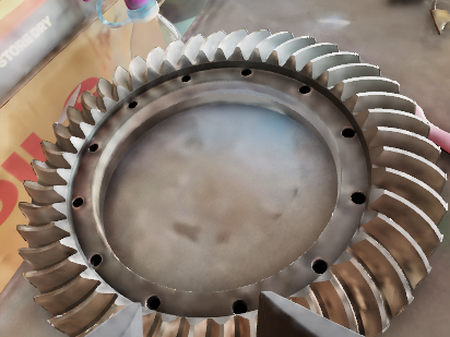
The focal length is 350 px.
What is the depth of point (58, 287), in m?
0.23
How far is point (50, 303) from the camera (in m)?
0.21
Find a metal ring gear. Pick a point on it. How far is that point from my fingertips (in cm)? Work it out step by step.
Where the fingertips would meet: at (199, 320), depth: about 8.5 cm
Metal ring gear: at (388, 201), depth: about 19.3 cm
Ahead = object depth - fingertip depth = 19.3 - 8.5 = 10.8 cm
Right of the fingertips: about 10.9 cm
Down from the fingertips: about -2.9 cm
Distance = sqrt(ahead^2 + right^2 + down^2) = sqrt(10.8^2 + 10.9^2 + (-2.9)^2) = 15.6 cm
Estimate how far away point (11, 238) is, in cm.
51.5
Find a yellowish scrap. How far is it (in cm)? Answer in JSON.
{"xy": [440, 20], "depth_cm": 30.0}
